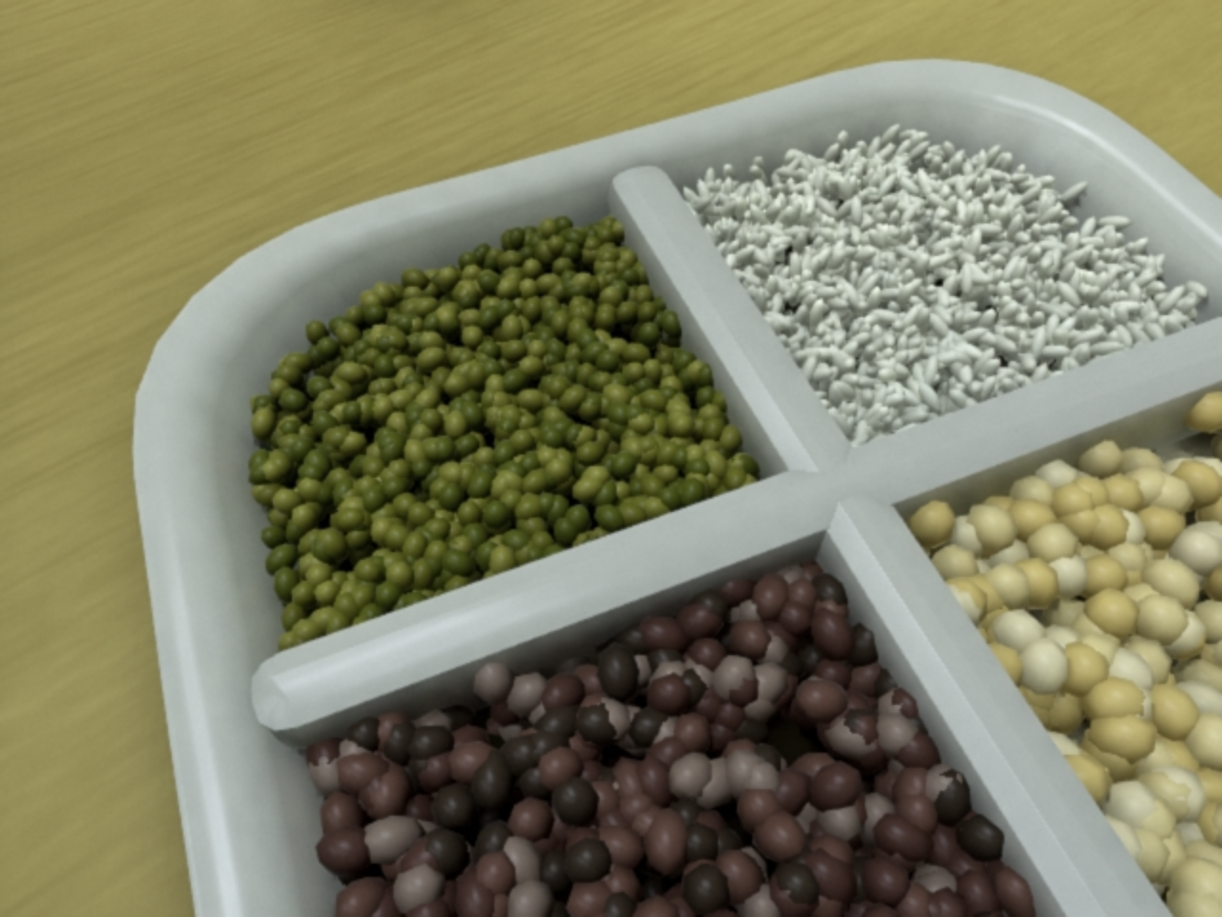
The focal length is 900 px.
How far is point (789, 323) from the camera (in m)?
0.14
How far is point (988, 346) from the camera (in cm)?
14.0
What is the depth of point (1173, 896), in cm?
9.4
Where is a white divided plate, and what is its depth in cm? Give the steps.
Pixel: (184, 480)
Edges: (136, 488), (1011, 488)
Size in the image = 1011 - 136 = 875 px
True size ≈ 11.5 cm
Distance = focal length · true size / size in the image = 900 · 11.5 / 875 = 11.8 cm
